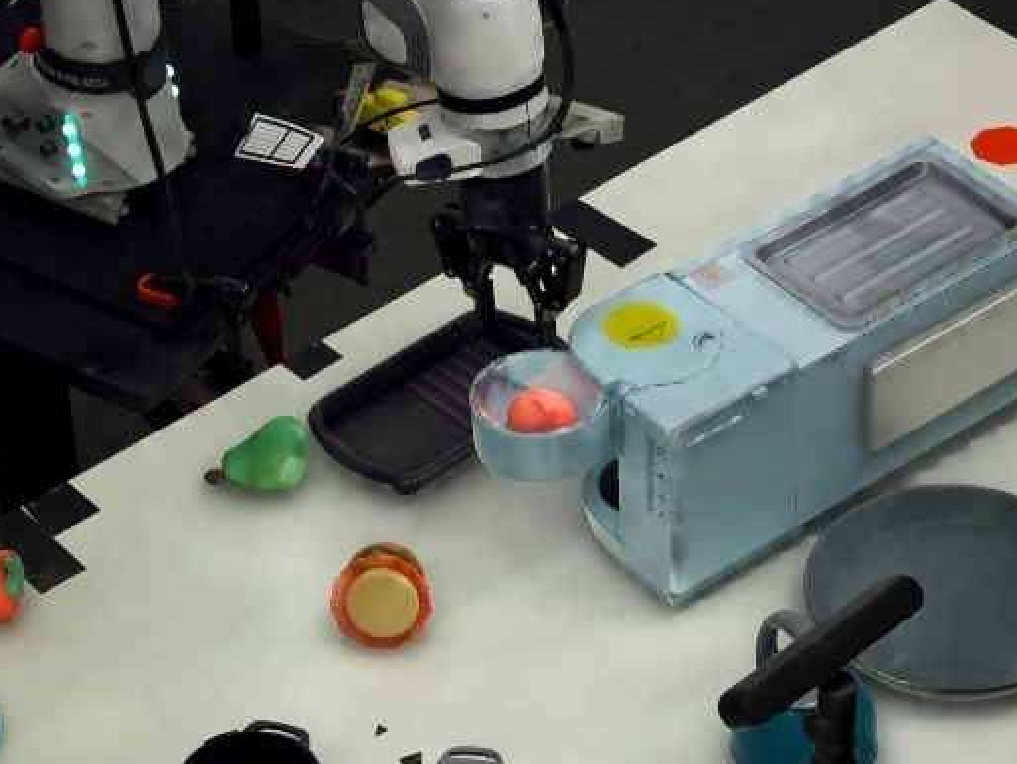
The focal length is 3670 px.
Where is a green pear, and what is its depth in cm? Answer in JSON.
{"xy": [287, 460], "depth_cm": 323.6}
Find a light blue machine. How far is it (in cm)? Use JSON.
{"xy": [671, 369], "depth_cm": 307.6}
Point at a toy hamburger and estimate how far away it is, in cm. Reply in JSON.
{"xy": [380, 602], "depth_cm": 308.7}
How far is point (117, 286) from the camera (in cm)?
349.1
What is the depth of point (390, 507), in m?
3.258
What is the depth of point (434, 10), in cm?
290.9
